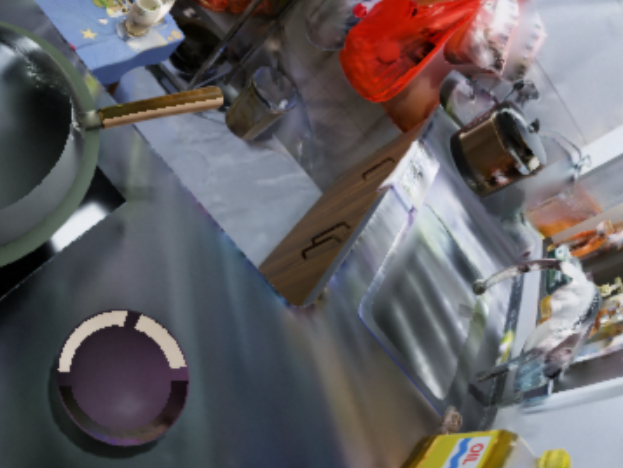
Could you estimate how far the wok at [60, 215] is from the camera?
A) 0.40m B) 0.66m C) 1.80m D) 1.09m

A

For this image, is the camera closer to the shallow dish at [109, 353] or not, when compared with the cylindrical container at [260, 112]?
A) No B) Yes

B

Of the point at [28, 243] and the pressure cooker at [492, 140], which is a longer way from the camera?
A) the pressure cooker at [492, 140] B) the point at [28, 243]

A

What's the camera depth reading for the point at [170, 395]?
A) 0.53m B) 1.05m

A

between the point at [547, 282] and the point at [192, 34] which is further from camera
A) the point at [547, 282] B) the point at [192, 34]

B

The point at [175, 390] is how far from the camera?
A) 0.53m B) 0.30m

A

